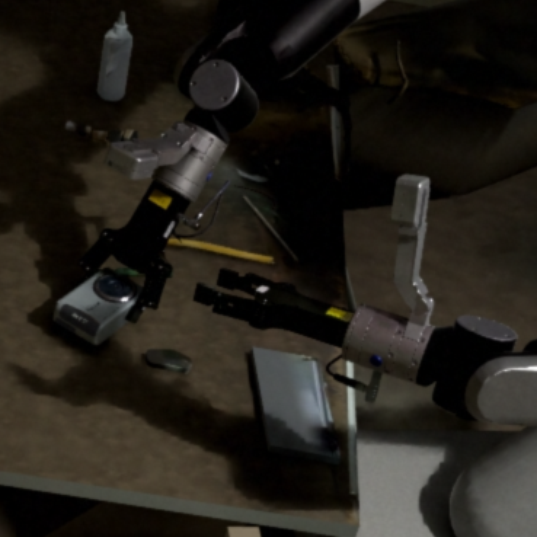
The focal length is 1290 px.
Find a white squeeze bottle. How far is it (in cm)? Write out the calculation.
Location: (120, 48)
Opposite edges: (109, 100), (122, 11)
Apparent size = √((122 − 109)² + (100 − 11)²) = 90 px
Physical size ≈ 12.7 cm
Distance = focal length × physical size ÷ apparent size = 1290 × 12.7 ÷ 90 = 182.0 cm
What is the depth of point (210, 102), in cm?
140.6
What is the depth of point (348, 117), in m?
1.95
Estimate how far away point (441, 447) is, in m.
2.10
